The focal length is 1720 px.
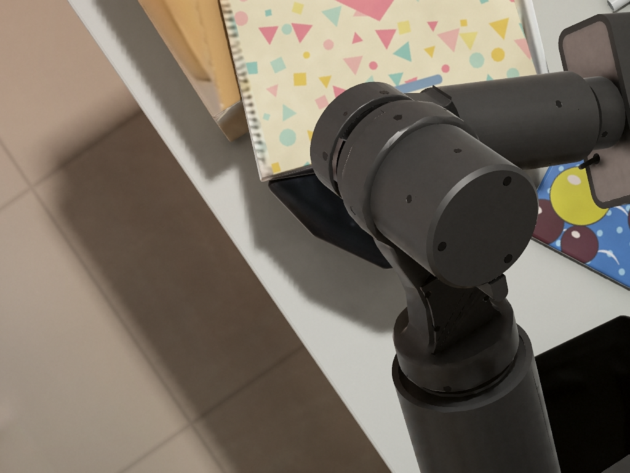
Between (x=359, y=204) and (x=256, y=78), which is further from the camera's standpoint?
(x=256, y=78)

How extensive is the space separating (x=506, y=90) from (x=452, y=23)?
0.469 meters

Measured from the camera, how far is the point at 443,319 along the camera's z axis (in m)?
0.821

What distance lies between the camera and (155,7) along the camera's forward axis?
1343 mm

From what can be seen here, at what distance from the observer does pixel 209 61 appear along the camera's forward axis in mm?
1337

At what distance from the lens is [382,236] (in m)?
0.780

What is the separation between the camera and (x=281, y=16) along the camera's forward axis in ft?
4.316

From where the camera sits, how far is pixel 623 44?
87.2cm

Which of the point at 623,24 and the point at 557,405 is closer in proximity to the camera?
the point at 623,24

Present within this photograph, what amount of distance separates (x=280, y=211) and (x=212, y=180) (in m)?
0.064

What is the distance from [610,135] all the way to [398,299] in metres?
0.590

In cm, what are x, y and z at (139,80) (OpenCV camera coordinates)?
(-15.0, -13.3, 147.4)

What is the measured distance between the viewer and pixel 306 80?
51.56 inches

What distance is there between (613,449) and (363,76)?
1.094ft

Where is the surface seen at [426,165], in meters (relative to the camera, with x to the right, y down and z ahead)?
(0.048, -0.031, 0.744)

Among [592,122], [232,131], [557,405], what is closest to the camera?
[592,122]

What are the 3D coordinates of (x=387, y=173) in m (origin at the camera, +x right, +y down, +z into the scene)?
(0.032, -0.027, 0.757)

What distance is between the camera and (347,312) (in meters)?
1.447

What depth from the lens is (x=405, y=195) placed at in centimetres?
74.5

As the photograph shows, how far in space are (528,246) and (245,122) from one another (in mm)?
259

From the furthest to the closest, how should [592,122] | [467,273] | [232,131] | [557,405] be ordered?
1. [232,131]
2. [557,405]
3. [592,122]
4. [467,273]

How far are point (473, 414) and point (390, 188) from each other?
0.141 metres

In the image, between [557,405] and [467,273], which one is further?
[557,405]
